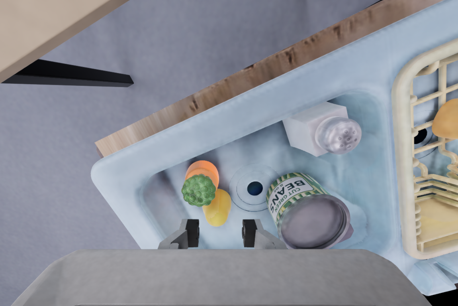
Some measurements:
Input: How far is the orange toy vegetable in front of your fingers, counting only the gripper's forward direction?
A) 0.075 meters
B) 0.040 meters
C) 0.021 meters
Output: C
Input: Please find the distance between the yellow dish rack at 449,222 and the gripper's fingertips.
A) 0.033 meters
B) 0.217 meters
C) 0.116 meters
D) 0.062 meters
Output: B
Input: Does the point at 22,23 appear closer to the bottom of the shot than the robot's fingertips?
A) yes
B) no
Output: B
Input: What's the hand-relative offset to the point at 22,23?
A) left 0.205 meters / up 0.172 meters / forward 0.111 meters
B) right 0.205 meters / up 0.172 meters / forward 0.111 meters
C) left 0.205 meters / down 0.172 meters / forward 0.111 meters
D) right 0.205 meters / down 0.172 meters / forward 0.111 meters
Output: A
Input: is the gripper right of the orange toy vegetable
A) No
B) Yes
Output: B
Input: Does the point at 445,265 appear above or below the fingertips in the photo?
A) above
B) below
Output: B
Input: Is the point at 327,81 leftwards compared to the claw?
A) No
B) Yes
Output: A
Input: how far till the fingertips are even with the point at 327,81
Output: 0.007 meters
